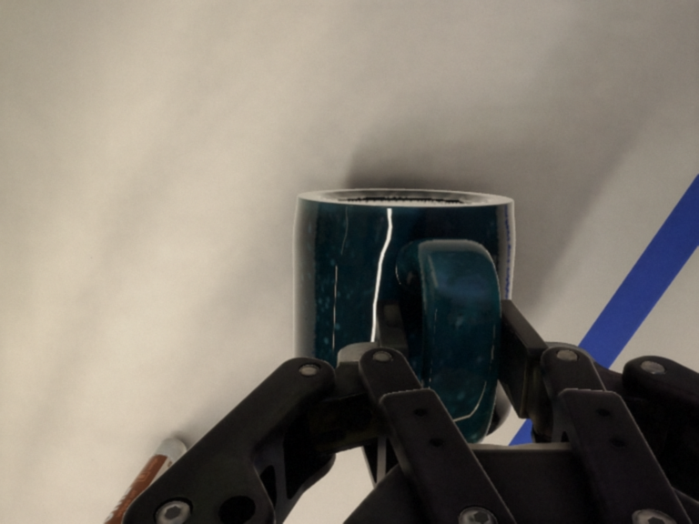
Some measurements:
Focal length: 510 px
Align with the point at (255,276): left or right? Going by the photo, left.
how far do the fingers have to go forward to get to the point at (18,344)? Something like 105 millimetres.
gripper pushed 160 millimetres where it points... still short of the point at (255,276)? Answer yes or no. no
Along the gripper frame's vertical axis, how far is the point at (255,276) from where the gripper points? The TCP, moving up or down in gripper coordinates to center on the point at (255,276), needs to go 21 millimetres down.
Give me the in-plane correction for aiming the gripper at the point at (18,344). The move is 223 millimetres to the left and 63 millimetres down.
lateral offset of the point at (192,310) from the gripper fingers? 120 millimetres to the left or so.
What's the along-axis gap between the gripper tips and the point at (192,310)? Something like 105 millimetres.
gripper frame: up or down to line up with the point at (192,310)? To aim directly at the point at (192,310), the end effector must shift, in its own frame, down.
